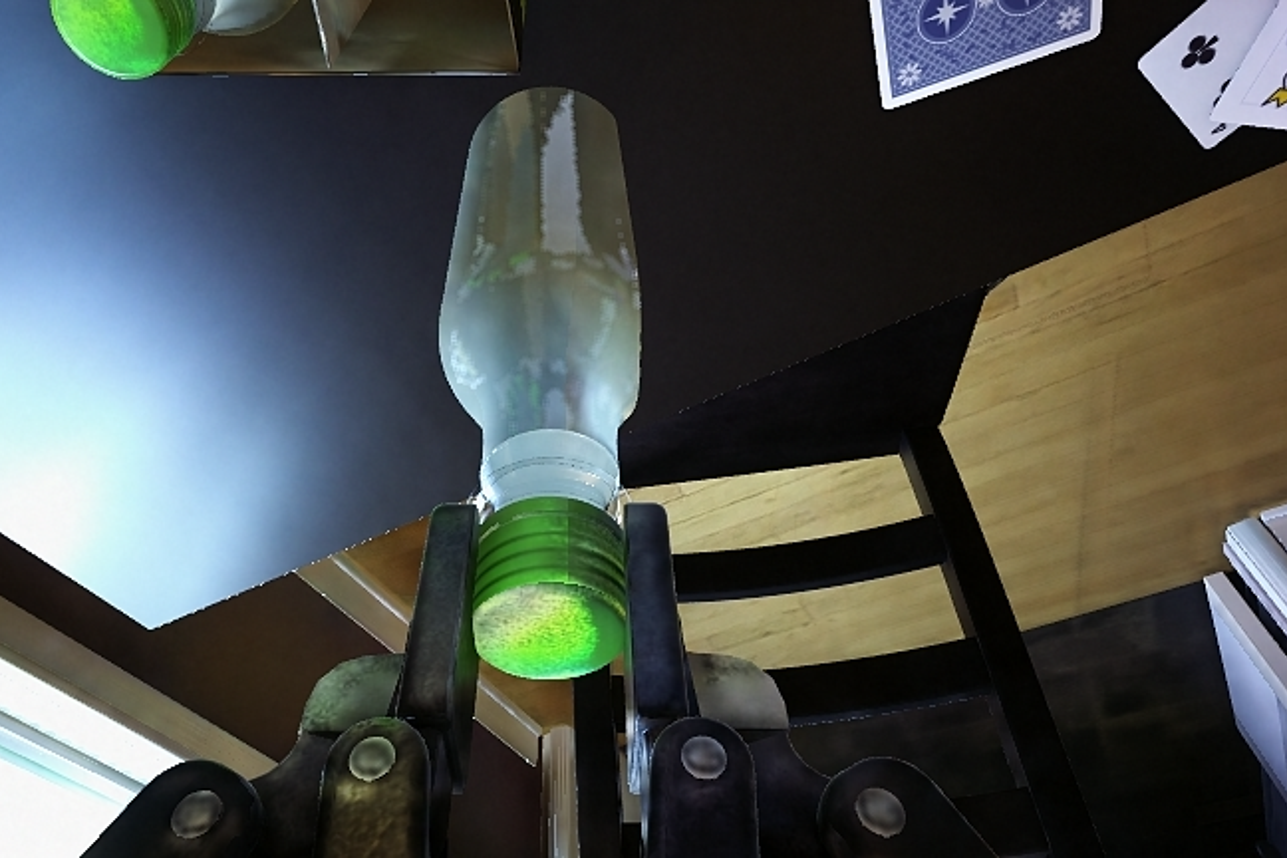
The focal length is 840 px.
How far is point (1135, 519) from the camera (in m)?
1.659
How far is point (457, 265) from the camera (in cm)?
18.0
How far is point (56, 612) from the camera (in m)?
1.136
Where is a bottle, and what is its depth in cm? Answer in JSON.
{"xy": [551, 362], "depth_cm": 15.6}
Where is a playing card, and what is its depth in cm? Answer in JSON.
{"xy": [1186, 72], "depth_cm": 35.7}
